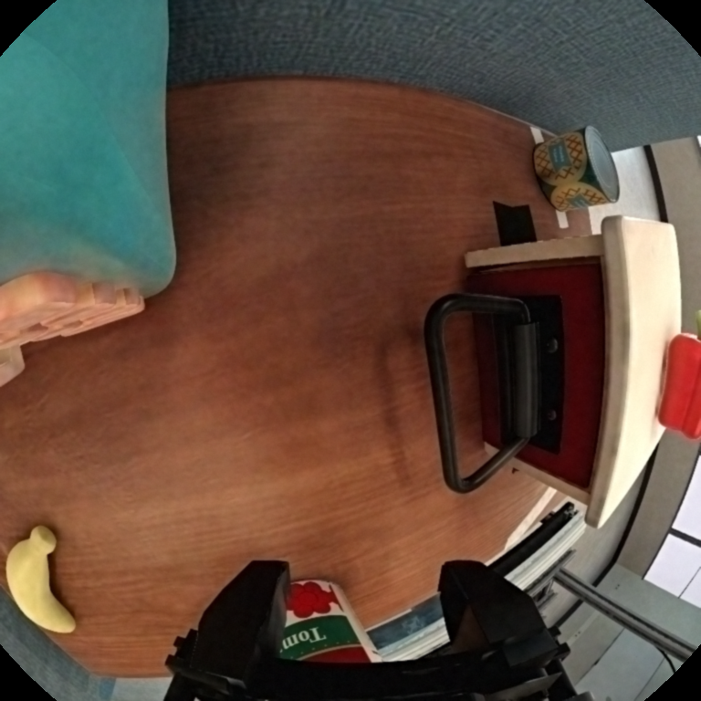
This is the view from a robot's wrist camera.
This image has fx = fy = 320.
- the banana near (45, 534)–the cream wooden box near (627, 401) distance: 0.29 meters
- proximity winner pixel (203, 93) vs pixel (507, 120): pixel (203, 93)
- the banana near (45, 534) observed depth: 0.09 meters
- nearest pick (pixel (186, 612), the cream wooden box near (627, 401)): the cream wooden box near (627, 401)
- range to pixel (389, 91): 0.14 meters
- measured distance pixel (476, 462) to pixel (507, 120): 0.26 meters
